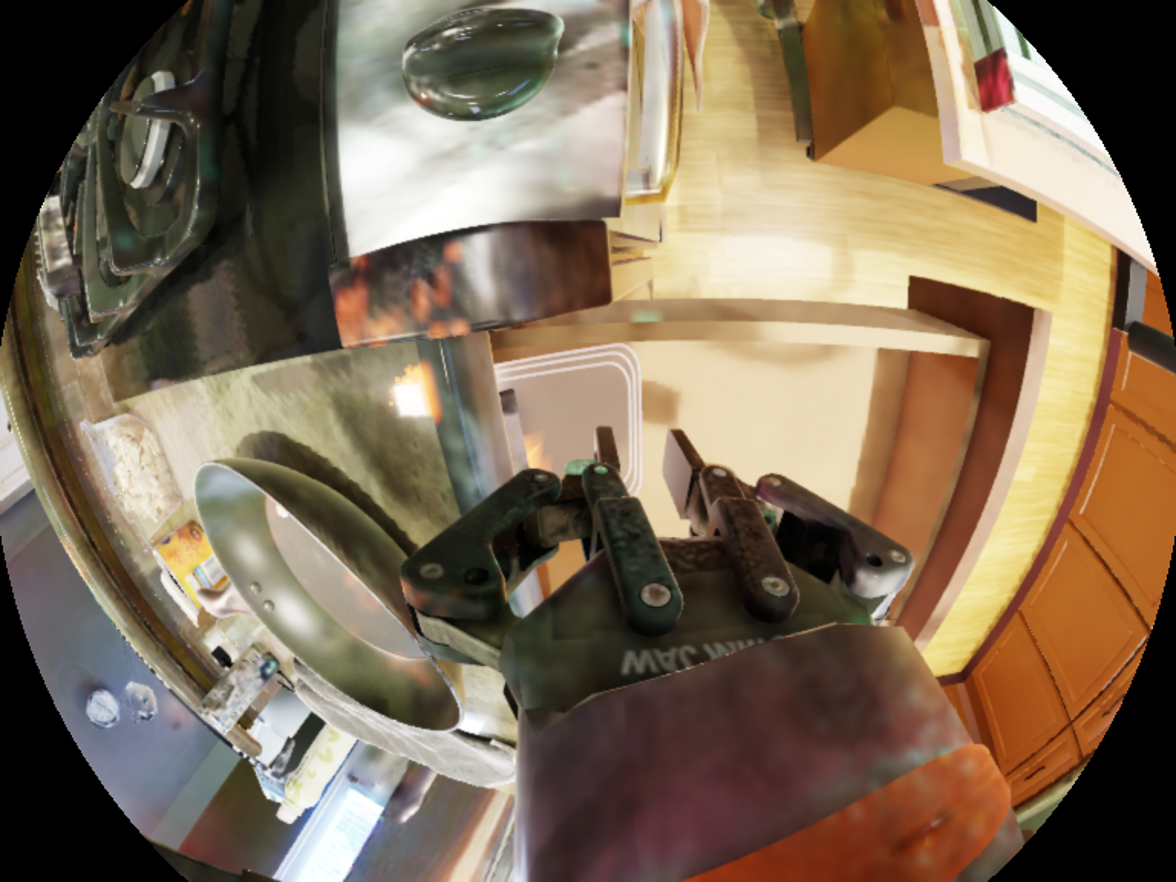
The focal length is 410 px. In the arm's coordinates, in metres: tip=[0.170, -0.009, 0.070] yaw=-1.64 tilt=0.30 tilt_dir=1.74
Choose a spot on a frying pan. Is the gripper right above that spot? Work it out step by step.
Frying pan: at (356, 640)
Spot straight below the gripper: (663, 362)
Error right in the picture ≈ -0.172 m
Error up in the picture ≈ -0.163 m
Picture right, in the arm's axes = (cos(yaw), sin(yaw)) = (cos(-1.64), sin(-1.64)) = (-0.069, -0.998)
Picture up, in the arm's axes = (-sin(yaw), cos(yaw)) = (0.998, -0.069)
Move = error right × picture right + error up × picture up = -0.172 × (-0.069, -0.998) + (-0.163) × (0.998, -0.069) = (-0.151, 0.183) m
Goal = tip + move = (0.170, -0.009) + (-0.151, 0.183) = (0.019, 0.174) m
Distance to move = √((-0.151)² + 0.183²) = 0.237 m
Lined up (within 0.02 m)? 0.237 ≥ 0.02, so no
